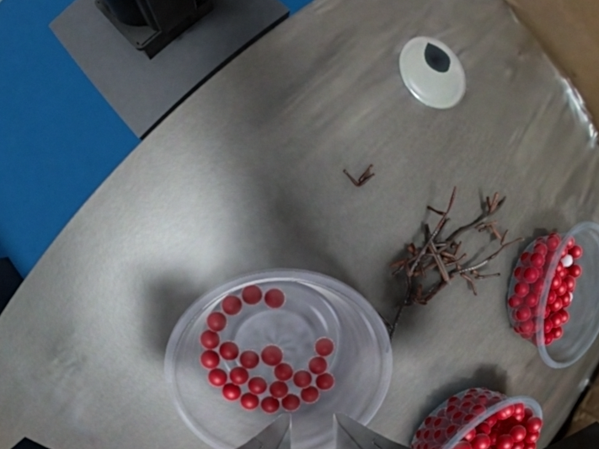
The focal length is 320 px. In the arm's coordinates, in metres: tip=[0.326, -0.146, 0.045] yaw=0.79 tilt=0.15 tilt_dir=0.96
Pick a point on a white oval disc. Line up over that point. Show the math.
White oval disc: at (439, 70)
Spot straight below the gripper: (292, 358)
Gap right in the image ≈ 0.113 m
Gap up in the image ≈ 0.201 m
Image right, in the arm's axes = (cos(yaw), sin(yaw)) = (cos(0.79), sin(0.79)) = (0.704, 0.710)
Image up, in the arm's axes = (-sin(yaw), cos(yaw)) = (-0.710, 0.704)
Move = gap right · image right + gap up · image up = 0.113 · (0.704, 0.710) + 0.201 · (-0.710, 0.704) = (-0.063, 0.222) m
New position = tip + move = (0.326, -0.146) + (-0.063, 0.222) = (0.263, 0.076) m
Distance to move = √((-0.063)² + 0.222²) = 0.231 m
Already lined up (within 0.02 m)? 0.231 ≥ 0.02, so no
